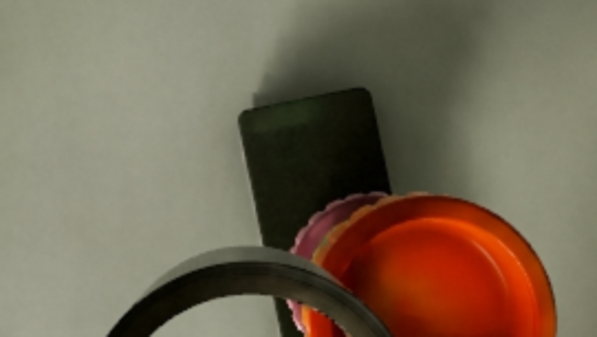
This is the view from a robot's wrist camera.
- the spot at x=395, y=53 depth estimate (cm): 26.5
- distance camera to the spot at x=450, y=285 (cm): 13.9
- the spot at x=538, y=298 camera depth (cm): 13.1
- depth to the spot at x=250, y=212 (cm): 25.6
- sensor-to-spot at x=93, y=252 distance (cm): 24.8
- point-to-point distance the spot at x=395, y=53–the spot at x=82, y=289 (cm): 16.2
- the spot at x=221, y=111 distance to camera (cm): 25.6
